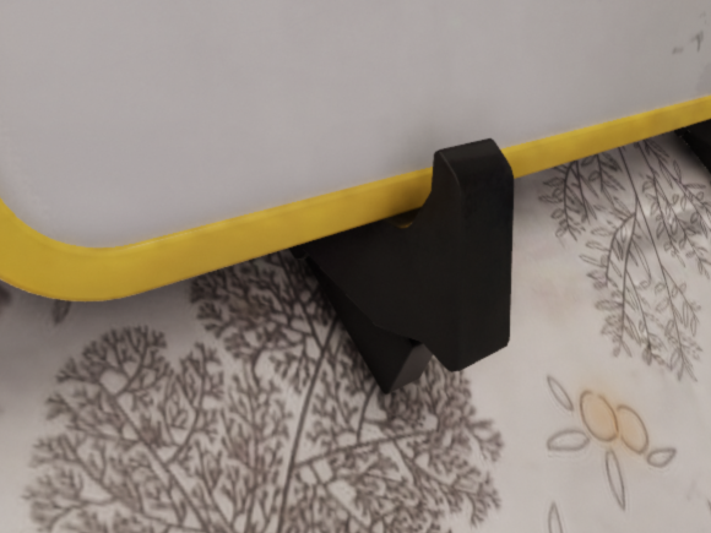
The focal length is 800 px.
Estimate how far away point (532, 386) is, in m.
0.14
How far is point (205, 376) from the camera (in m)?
0.11
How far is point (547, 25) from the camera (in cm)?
13.3
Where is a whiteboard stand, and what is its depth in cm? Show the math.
Position in the image: (445, 254)
Edge pixels: (403, 213), (495, 352)
Size in pixels = √((495 - 403)² + (352 - 213)²) = 167 px
Actual size ≈ 2.4 cm
Depth = focal length · actual size / size in pixels = 800 · 2.4 / 167 = 11.5 cm
